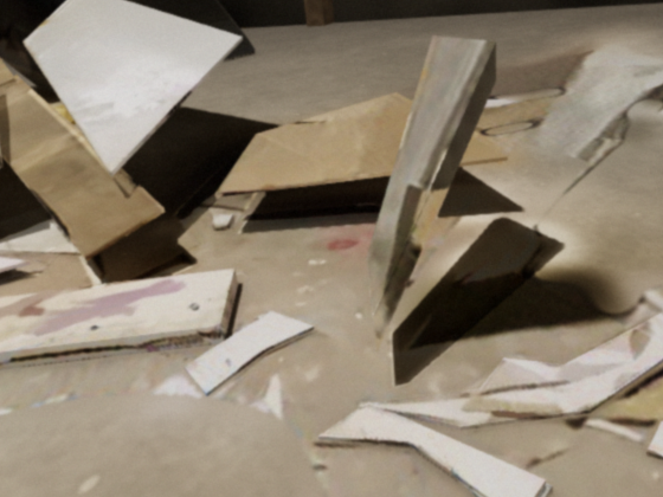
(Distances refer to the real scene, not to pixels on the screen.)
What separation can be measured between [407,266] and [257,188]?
0.28 meters

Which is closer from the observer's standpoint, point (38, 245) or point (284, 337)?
point (284, 337)

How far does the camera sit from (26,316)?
53.0cm

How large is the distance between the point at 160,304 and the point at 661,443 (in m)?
0.39

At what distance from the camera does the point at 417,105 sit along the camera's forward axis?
19.23 inches

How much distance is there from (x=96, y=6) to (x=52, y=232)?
0.57m

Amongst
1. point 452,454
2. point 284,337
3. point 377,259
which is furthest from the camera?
point 284,337

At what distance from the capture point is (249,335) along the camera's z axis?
491mm

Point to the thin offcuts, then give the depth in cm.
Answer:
(628, 354), 41.9 cm

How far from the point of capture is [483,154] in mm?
629

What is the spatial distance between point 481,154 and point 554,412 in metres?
0.32

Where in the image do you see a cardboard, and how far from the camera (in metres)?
(340, 149), 0.711 metres

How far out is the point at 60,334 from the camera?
0.50 metres

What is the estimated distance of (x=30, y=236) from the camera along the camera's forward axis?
29.34 inches

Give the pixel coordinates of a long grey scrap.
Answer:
(432, 130)

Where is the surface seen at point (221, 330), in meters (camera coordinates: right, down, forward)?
(-0.089, 0.067, 0.488)

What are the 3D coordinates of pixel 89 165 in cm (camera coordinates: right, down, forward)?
(-28.2, -9.7, 69.6)

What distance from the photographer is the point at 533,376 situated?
40.9 cm

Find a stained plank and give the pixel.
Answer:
[46, 320]

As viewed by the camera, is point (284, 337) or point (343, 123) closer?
point (284, 337)

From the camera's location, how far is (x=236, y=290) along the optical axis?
1.855ft
